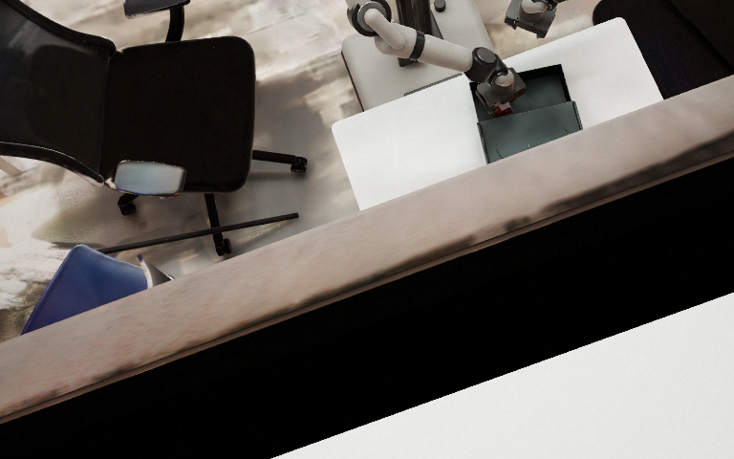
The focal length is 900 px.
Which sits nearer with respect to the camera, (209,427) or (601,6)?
(209,427)

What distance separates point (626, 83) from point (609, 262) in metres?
0.810

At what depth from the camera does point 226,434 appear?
204.5 cm

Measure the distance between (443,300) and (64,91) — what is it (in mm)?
1676

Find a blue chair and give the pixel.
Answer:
[103,283]

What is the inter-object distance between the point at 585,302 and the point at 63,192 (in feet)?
6.665

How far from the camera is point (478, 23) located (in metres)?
2.986

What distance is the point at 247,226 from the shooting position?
117.69 inches

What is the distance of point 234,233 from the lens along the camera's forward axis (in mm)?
3106

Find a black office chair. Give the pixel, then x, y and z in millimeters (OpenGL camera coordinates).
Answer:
(184, 134), at (-552, 288, -2725)

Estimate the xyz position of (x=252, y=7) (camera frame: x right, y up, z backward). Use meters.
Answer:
(-0.424, 0.825, -3.334)

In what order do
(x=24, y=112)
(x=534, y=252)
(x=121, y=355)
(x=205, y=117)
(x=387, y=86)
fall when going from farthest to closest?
(x=387, y=86)
(x=205, y=117)
(x=24, y=112)
(x=121, y=355)
(x=534, y=252)

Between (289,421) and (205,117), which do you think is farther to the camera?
(205,117)

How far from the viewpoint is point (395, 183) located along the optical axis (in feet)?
7.476

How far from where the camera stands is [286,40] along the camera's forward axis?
10.759ft

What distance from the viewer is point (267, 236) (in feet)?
10.132

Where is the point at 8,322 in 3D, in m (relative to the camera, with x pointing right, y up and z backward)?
(-1.249, -0.324, -3.127)

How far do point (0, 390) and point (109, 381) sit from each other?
0.680 ft

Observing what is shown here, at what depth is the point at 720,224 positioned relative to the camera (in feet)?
5.344
